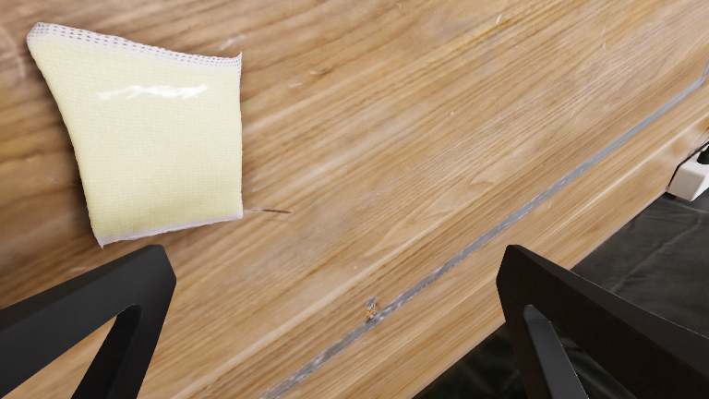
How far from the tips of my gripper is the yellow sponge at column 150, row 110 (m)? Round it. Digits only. 0.12
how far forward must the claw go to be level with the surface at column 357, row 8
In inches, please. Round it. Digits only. 6
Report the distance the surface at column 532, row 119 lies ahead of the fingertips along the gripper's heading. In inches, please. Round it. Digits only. 10
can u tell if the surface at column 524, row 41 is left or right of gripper right
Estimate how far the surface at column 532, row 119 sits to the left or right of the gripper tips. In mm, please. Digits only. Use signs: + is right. 185
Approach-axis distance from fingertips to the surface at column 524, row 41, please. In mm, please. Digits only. 238
